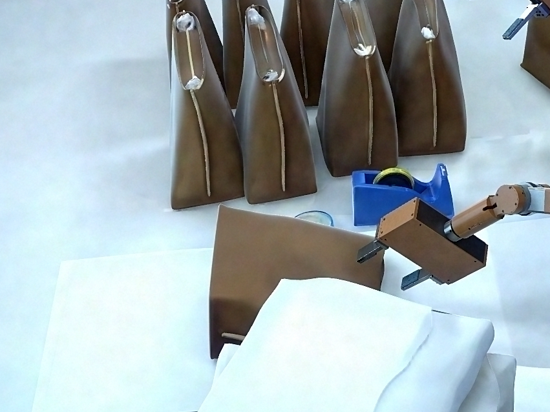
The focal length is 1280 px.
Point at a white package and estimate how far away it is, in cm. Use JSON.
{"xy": [328, 369], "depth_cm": 165.6}
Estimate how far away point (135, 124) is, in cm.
288.0
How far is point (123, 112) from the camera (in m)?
2.93
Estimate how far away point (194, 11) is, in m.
2.77
